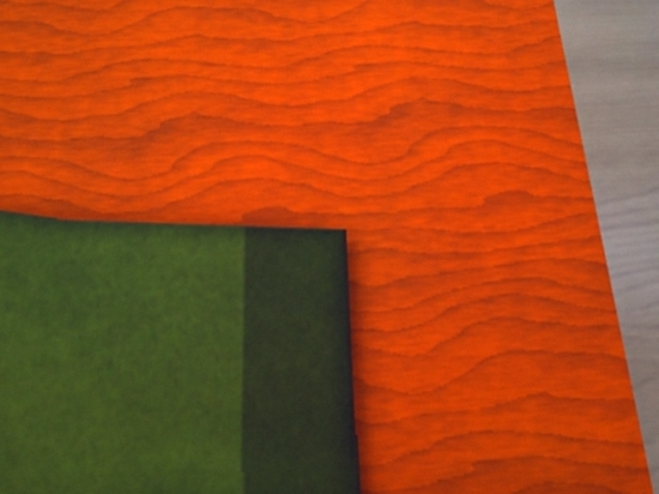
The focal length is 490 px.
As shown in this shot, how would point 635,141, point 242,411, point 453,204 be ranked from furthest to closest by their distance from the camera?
point 635,141 → point 453,204 → point 242,411

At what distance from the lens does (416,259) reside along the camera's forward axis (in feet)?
0.407

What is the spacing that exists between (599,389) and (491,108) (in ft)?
0.254

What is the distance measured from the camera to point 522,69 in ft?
0.458

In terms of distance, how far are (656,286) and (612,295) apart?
4.80 inches

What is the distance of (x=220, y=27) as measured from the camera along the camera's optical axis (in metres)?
0.143

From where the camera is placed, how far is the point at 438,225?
0.415 ft

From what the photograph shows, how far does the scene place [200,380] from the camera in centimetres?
10.7

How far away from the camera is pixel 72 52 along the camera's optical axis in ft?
0.463

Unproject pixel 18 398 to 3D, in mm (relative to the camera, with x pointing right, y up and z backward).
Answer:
(-67, -33, -106)

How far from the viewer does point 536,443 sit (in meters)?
0.112

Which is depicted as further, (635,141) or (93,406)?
(635,141)

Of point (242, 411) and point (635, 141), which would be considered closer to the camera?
point (242, 411)

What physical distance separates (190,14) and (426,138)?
79 millimetres

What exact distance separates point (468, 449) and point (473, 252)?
4.7 cm

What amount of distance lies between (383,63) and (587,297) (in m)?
0.083

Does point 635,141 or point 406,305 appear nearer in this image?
point 406,305

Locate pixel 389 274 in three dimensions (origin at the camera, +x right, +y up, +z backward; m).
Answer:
(0.015, -0.007, -0.123)

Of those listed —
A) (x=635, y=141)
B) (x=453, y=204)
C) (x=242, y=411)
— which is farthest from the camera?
(x=635, y=141)

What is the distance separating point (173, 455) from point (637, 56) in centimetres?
28.0

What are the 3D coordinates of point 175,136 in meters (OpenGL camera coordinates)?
(-0.042, 0.030, -0.134)

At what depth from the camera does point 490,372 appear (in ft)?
0.381

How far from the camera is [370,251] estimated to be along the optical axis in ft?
0.409
